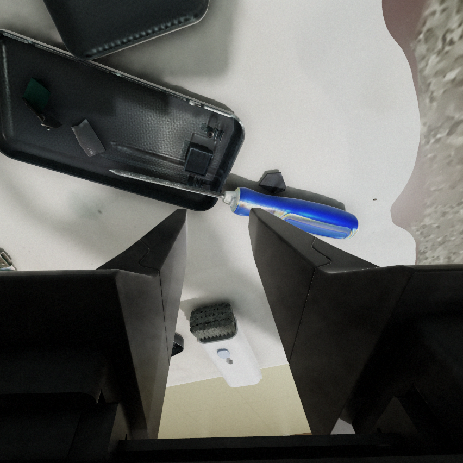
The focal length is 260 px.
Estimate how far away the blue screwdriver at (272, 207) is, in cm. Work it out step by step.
Physical span ≈ 16.6 cm
Endpoints: (115, 169), (359, 229)
Apparent span = √((359 - 115)² + (229 - 169)²) = 251 px
Depth = focal length · physical span / apparent span = 260 · 16.6 / 251 = 17.2 cm
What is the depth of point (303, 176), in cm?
17.7
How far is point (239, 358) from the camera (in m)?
0.266
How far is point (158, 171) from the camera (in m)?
0.173
